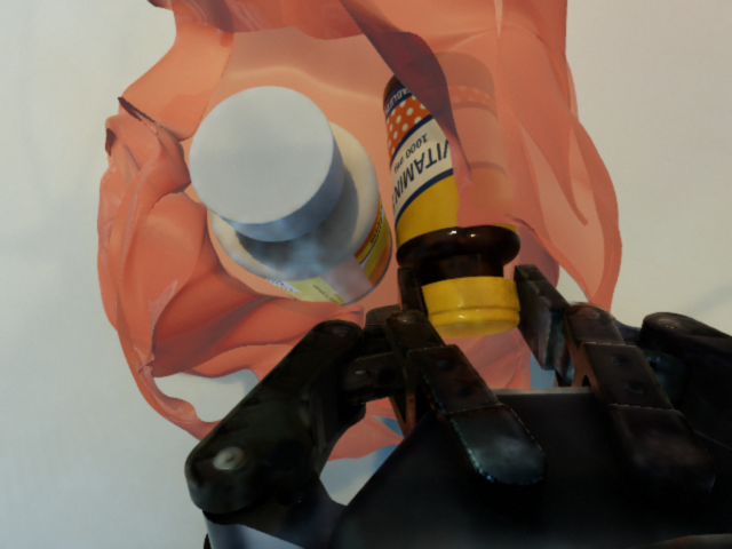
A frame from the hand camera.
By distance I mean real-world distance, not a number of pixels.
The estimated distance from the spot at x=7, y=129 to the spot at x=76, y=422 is 15.2 centimetres.
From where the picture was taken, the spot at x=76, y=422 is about 20.4 centimetres away.
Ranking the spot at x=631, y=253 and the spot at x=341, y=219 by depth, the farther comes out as the spot at x=631, y=253.
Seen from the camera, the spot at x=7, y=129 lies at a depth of 23.1 centimetres.
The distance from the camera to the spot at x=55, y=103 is 23.4 centimetres.
